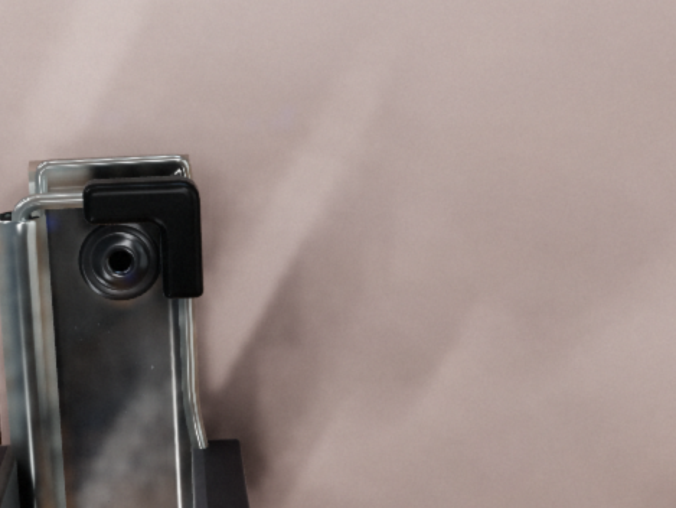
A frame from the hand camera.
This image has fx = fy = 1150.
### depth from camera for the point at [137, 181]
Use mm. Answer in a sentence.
That's 145mm.

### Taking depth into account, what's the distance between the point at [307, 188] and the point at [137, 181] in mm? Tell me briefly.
Somewhere around 23mm.

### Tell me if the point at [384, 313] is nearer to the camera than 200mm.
Yes

